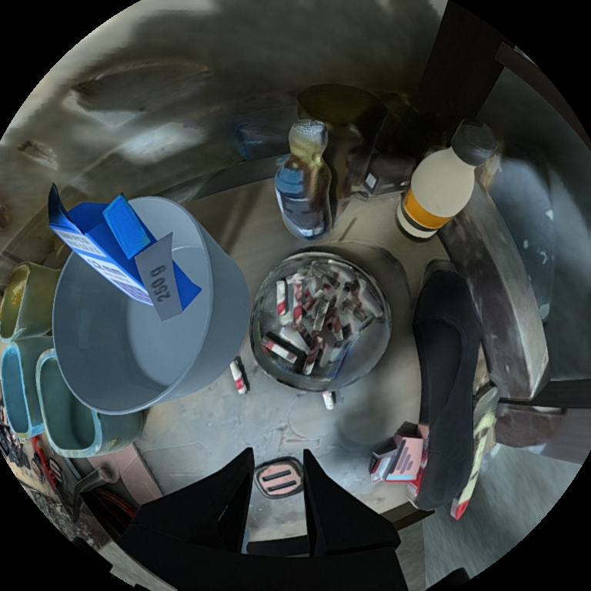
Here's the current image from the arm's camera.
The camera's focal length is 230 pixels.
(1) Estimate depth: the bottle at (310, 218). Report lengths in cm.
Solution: 17.9
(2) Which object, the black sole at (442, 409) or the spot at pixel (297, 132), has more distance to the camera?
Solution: black sole at (442, 409)
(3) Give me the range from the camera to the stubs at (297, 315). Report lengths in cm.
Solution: 18.2
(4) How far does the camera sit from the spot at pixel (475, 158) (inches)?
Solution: 3.6
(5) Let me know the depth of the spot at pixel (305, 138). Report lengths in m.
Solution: 0.111
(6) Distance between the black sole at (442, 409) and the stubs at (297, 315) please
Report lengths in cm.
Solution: 15.6
